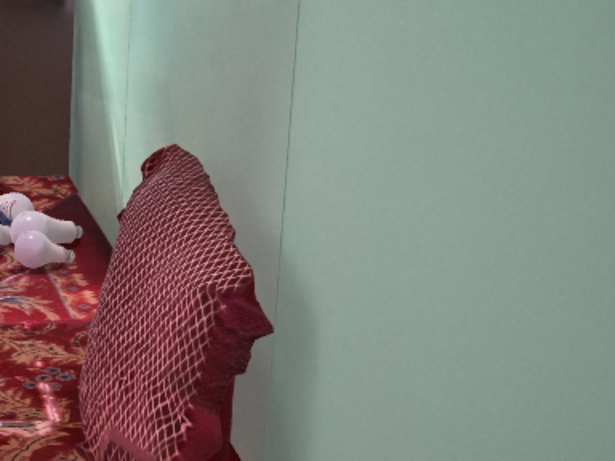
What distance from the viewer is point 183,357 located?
7.201 ft

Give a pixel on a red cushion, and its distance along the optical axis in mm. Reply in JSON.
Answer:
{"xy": [173, 317], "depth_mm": 2221}

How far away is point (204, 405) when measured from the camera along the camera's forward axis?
2.186m

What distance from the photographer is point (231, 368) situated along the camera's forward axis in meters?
2.170

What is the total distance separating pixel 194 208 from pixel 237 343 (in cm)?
23.4

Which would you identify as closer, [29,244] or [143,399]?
[143,399]

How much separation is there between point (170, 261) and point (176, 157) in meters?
0.262

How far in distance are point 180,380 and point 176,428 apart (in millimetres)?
60

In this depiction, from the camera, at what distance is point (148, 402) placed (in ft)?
7.379

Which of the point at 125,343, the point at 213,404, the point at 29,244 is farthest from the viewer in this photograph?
the point at 29,244

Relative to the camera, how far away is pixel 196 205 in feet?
7.648

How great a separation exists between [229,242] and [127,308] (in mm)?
218

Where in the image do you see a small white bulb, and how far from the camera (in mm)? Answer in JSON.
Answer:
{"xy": [44, 253], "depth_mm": 3147}

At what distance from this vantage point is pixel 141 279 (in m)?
2.346

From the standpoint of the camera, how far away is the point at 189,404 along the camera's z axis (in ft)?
7.190

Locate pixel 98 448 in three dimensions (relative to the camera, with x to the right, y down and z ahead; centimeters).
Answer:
(-26.6, 27.9, 241.0)

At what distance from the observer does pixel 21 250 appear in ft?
10.307

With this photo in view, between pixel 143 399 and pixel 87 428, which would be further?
pixel 87 428

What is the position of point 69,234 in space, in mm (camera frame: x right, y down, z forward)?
(-412, 7, 3276)
